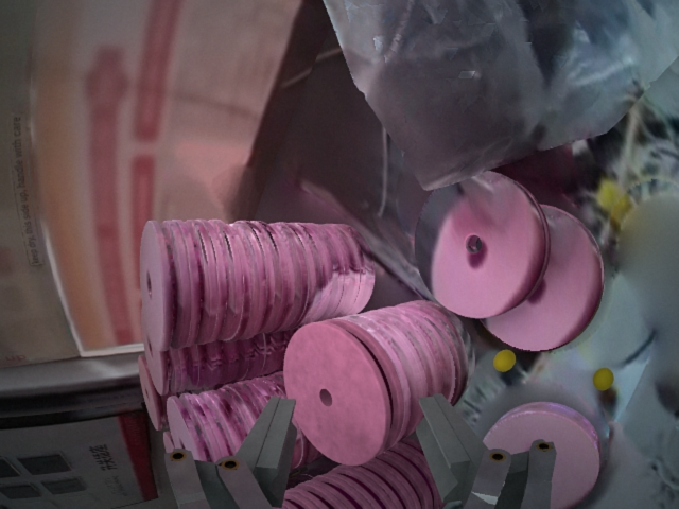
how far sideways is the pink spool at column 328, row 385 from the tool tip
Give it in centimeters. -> left 1.5 centimeters
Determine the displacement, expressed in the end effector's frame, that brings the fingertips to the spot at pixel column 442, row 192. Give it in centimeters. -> right 5.5 centimeters, up 11.7 centimeters and forward 4.6 centimeters
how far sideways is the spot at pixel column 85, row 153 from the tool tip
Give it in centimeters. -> left 26.7 centimeters
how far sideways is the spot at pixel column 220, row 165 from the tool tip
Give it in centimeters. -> left 14.7 centimeters
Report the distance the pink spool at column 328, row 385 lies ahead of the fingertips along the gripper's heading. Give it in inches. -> 0.7 inches
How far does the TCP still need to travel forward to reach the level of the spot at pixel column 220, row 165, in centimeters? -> 21.2 centimeters
